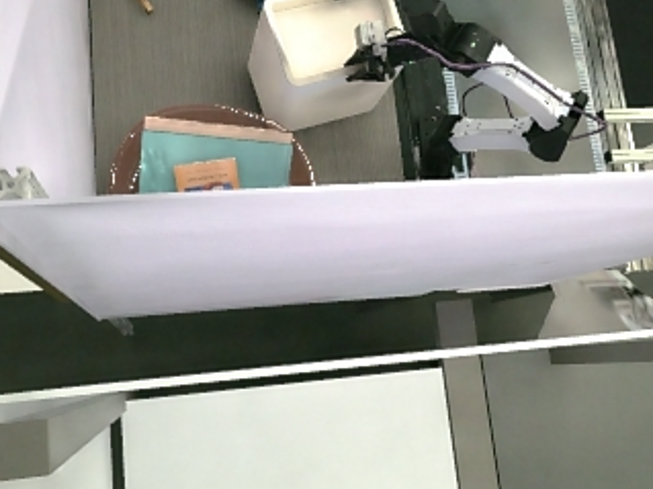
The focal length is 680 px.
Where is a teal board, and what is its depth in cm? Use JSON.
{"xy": [258, 170], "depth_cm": 143.4}
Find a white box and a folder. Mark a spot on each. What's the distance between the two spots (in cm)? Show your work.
White box: pixel (308, 91), depth ≈ 136.6 cm
Folder: pixel (260, 134), depth ≈ 142.7 cm
Gap in the image plane ≈ 12.5 cm
Depth gap = 142.7 − 136.6 = 6.1 cm
Distance = √(gap in the image plane² + depth gap²) = √(12.5² + 6.1²) = 13.9 cm
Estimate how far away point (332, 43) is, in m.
1.388
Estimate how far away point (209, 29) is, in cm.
160.4
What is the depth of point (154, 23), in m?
1.581
